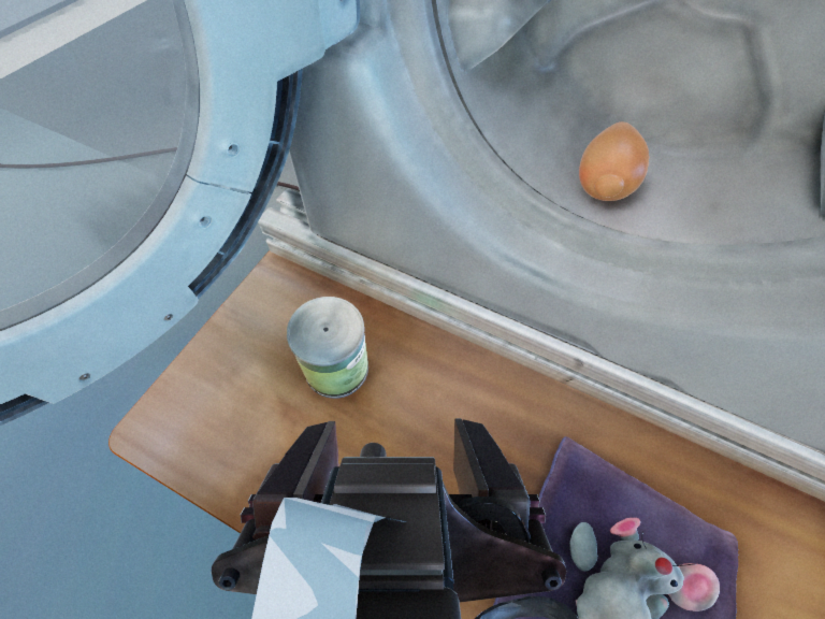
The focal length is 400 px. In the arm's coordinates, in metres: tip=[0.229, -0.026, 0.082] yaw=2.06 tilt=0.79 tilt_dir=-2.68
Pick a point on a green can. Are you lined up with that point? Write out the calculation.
Green can: at (338, 370)
Spot straight below the gripper: (397, 472)
Gap right in the picture ≈ -0.035 m
Gap up in the picture ≈ 0.047 m
Picture right, in the arm's axes = (cos(yaw), sin(yaw)) = (cos(2.06), sin(2.06)) = (-0.470, 0.883)
Picture up, in the arm's axes = (-sin(yaw), cos(yaw)) = (-0.883, -0.470)
Move = gap right × picture right + gap up × picture up = -0.035 × (-0.470, 0.883) + 0.047 × (-0.883, -0.470) = (-0.025, -0.053) m
Goal = tip + move = (0.229, -0.026) + (-0.025, -0.053) = (0.204, -0.079) m
Distance to move = √((-0.025)² + (-0.053)²) = 0.059 m
Lined up (within 0.02 m)? 0.059 ≥ 0.02, so no
